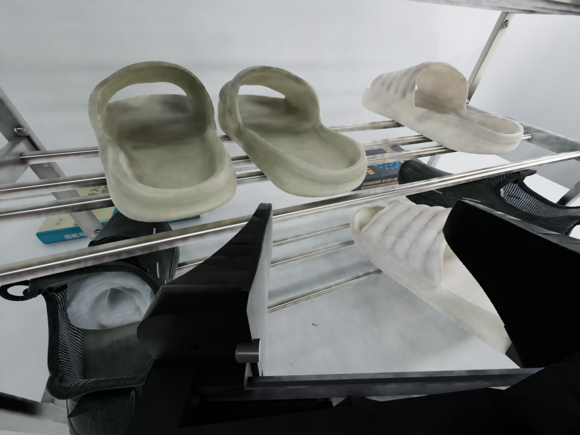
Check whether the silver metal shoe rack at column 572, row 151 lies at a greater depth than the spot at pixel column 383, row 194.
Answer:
yes
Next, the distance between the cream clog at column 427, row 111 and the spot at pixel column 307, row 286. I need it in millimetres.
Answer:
roughly 305 mm
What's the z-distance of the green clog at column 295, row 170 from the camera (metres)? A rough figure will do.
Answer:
Maybe 0.17 m.
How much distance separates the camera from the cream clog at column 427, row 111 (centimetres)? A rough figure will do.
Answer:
Approximately 30 cm.
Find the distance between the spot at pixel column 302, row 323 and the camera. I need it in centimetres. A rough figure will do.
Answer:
I'd say 33 cm.
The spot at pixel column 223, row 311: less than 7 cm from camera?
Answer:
yes
